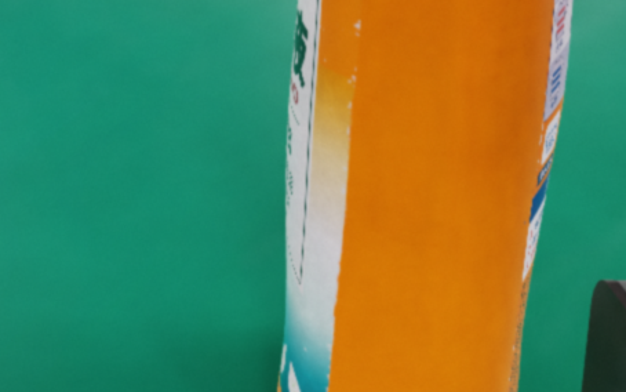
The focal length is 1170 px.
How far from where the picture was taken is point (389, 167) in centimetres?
27.1

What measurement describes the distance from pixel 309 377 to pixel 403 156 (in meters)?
0.079

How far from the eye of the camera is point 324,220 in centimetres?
28.9

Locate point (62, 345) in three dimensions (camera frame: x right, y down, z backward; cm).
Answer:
(-8.7, 5.2, -40.4)

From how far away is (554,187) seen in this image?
0.501 m

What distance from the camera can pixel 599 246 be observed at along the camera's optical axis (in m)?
0.467

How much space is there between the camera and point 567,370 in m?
0.407

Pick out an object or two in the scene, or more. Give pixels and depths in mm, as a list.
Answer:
- orange bottle (435, 166): 268 mm

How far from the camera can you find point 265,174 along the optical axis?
498mm

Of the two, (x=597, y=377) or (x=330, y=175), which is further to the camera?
(x=330, y=175)

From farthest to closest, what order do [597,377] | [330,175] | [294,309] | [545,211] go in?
[545,211]
[294,309]
[330,175]
[597,377]

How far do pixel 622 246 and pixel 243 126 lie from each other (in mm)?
174

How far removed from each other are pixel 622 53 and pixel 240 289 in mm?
278

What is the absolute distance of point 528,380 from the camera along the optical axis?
0.402 m

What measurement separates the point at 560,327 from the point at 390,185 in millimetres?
174

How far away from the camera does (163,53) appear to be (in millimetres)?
585

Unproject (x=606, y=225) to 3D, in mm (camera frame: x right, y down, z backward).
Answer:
(119, 12, -479)

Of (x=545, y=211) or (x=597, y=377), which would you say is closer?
(x=597, y=377)
